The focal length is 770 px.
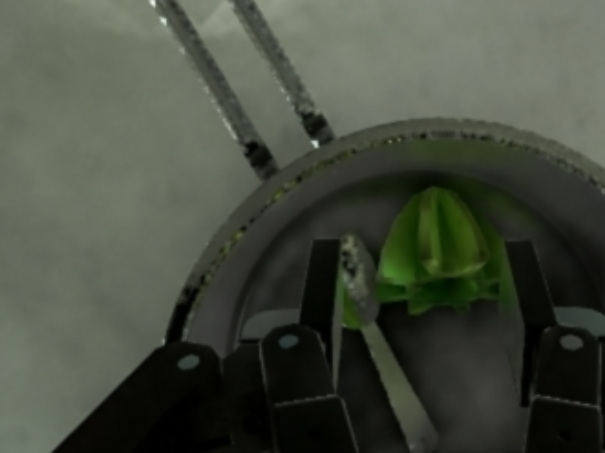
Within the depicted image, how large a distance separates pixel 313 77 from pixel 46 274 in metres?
0.142

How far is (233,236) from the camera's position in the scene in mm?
237

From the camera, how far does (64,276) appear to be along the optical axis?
34.6 cm

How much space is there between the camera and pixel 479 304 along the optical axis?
1.078ft

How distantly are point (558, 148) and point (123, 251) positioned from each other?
19.5 cm

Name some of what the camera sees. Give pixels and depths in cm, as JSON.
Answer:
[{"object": "teaspoon", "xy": [362, 291], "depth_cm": 32.7}]

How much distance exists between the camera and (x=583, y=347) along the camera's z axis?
0.470ft

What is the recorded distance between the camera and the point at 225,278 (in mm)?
267

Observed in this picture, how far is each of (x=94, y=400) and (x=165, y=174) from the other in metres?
0.099

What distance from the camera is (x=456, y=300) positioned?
31.3 cm

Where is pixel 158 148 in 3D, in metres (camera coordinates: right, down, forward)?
(-0.062, -0.035, 0.347)

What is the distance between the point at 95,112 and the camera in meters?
0.349

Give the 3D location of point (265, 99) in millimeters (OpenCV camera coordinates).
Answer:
(-16, -57, 345)

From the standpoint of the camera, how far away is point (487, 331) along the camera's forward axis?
0.328m
